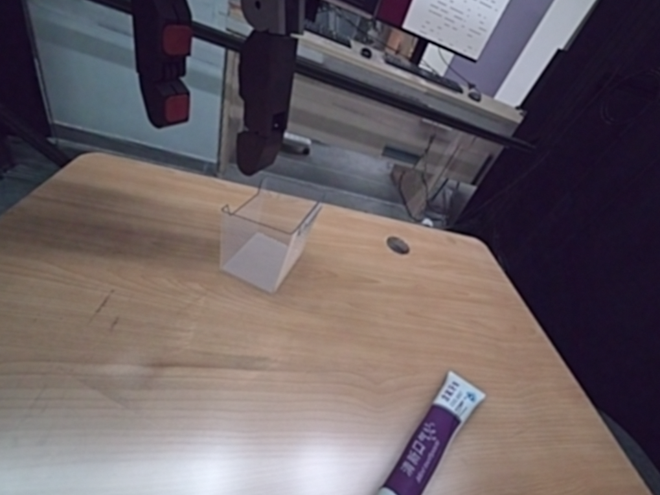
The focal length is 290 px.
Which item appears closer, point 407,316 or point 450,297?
point 407,316

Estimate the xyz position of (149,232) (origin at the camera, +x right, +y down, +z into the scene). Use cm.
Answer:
(-23.9, -2.2, 40.9)

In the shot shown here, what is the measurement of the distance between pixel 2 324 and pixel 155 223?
179 mm

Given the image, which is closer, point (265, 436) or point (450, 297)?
point (265, 436)

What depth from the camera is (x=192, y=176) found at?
0.52m

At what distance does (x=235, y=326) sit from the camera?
0.35 metres

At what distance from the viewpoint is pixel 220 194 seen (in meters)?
0.51

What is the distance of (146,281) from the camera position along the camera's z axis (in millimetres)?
356

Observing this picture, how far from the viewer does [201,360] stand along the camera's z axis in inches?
12.28

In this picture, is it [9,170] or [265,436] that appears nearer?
[265,436]

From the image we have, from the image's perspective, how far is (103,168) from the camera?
0.47 metres

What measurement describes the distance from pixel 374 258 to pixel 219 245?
0.817 feet

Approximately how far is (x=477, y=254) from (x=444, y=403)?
387mm

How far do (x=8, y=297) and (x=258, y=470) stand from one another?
0.29m

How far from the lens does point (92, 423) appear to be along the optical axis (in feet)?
0.84

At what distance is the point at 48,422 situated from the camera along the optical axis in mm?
249

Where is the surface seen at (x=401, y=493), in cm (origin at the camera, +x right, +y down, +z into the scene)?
(6.0, 20.2, 25.2)
